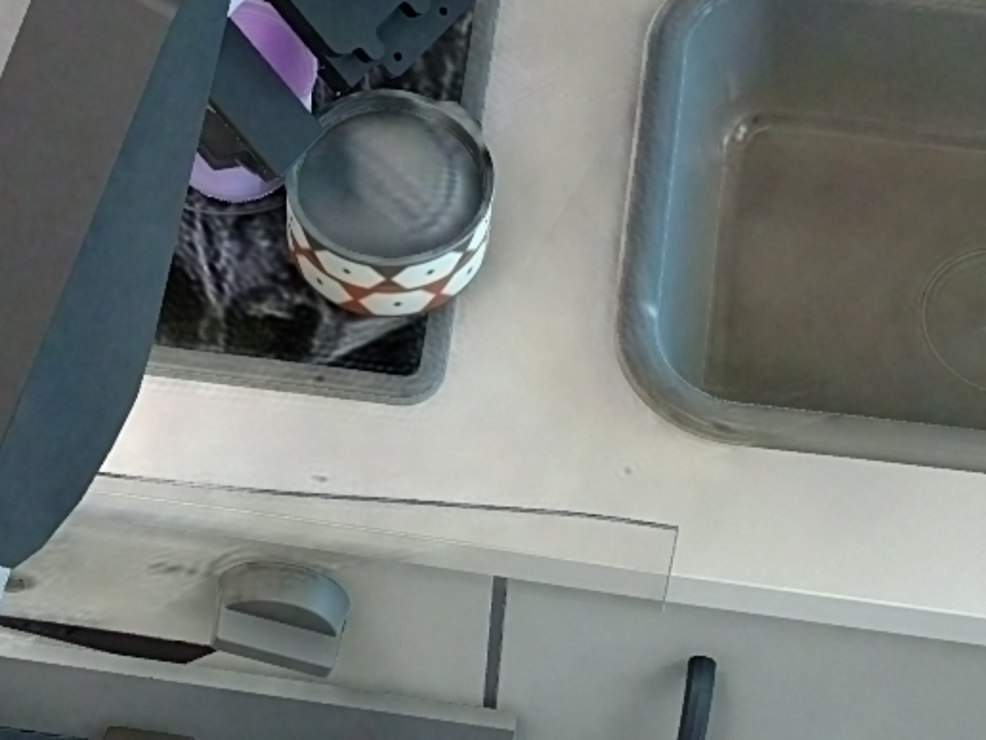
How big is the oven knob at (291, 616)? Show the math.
Actual size ≈ 4.1 cm
Endpoints: (215, 597), (343, 630)
Size in pixels = √((343 - 215)² + (630 - 597)²) = 132 px
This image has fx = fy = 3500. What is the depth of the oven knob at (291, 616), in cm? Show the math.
Depth = focal length · actual size / size in pixels = 3500 · 4.1 / 132 = 108.7 cm
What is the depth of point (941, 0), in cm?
112.9
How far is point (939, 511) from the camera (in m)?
1.04
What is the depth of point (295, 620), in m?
1.08
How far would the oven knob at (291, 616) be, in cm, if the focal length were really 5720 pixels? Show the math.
Depth = focal length · actual size / size in pixels = 5720 · 4.1 / 132 = 177.7 cm
